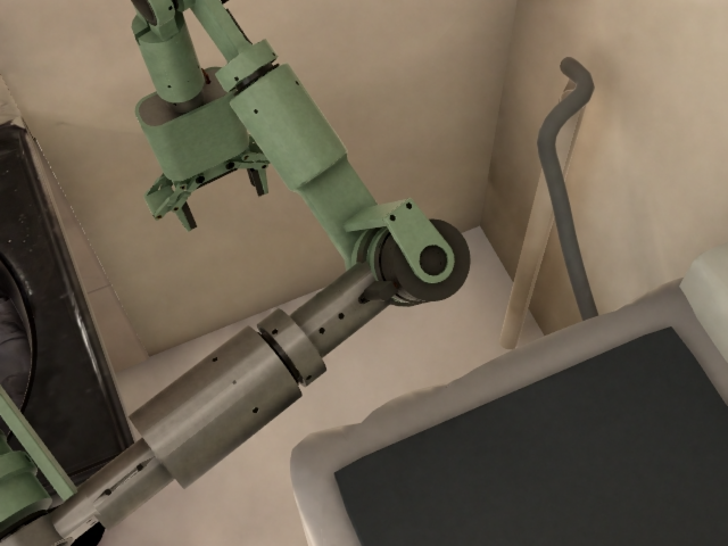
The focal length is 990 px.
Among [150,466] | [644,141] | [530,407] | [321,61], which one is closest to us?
[150,466]

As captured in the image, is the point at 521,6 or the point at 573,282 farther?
the point at 521,6

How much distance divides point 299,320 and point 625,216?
94.0cm

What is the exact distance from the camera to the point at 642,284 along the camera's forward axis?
1632 millimetres

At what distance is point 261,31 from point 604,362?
73.8 cm

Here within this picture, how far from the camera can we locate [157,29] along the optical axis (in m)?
0.838

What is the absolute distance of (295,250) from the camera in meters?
2.059

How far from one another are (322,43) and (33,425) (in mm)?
733

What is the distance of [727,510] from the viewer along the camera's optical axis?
0.999 meters

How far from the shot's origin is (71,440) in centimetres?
121.7

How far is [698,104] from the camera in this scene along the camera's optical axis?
127.9cm

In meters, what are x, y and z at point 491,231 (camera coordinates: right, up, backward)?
(0.293, 0.095, -2.255)

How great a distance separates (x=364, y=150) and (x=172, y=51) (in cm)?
101.2

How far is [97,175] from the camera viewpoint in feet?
5.236

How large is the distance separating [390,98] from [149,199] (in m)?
0.792

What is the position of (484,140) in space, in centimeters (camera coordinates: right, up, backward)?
(24.5, 27.0, -201.0)

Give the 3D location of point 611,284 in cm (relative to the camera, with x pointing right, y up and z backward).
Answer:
(43.9, -2.1, -174.7)

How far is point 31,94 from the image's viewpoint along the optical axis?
1392 mm

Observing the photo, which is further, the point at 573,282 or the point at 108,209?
the point at 108,209

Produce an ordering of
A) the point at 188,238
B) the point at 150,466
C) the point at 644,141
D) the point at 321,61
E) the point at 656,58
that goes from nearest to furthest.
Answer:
the point at 150,466 < the point at 656,58 < the point at 644,141 < the point at 321,61 < the point at 188,238

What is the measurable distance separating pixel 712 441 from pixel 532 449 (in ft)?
0.620

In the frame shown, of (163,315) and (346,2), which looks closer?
(346,2)

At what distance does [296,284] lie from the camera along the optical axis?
2185 millimetres
